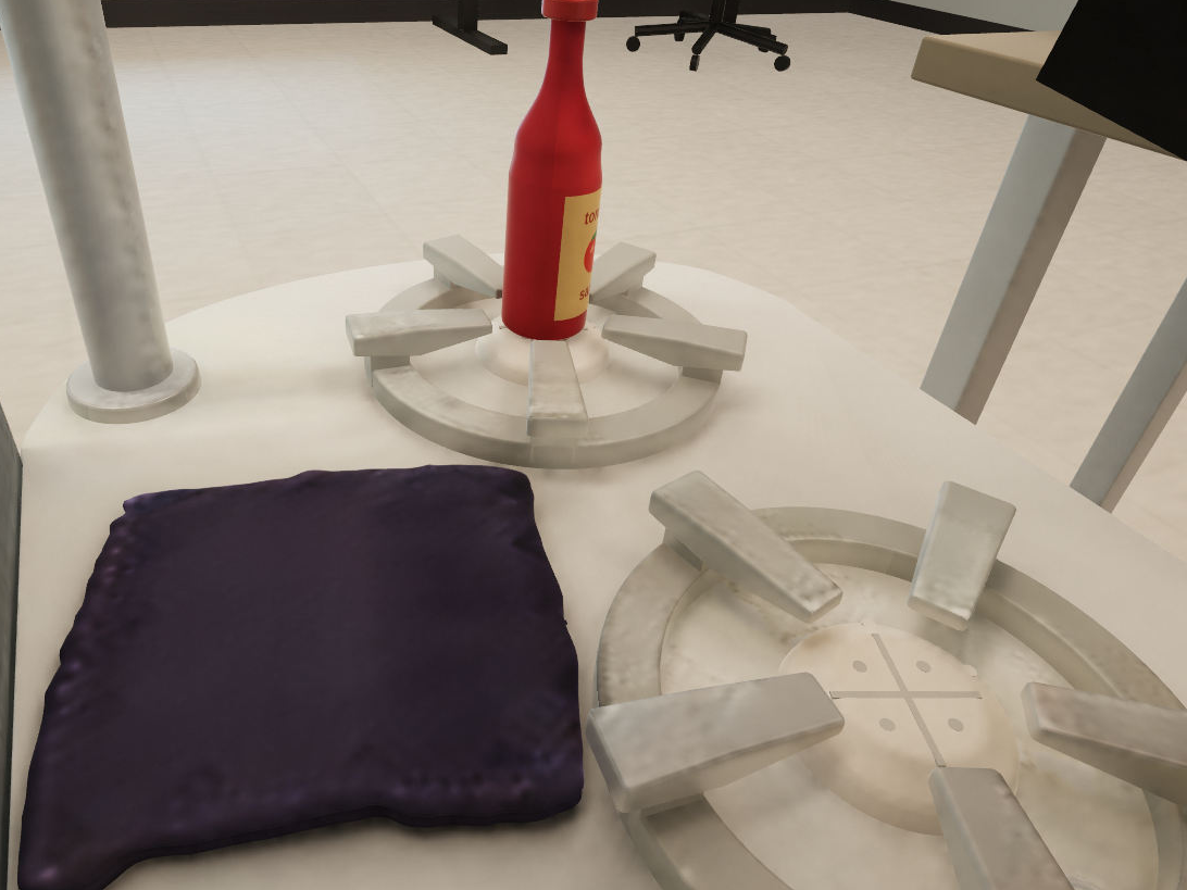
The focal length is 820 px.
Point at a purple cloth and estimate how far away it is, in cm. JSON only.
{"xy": [178, 636], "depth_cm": 18.3}
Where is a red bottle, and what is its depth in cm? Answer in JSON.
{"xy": [557, 158], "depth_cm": 25.4}
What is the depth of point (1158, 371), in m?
0.650
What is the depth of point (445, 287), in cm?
33.3
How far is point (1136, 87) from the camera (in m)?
0.107
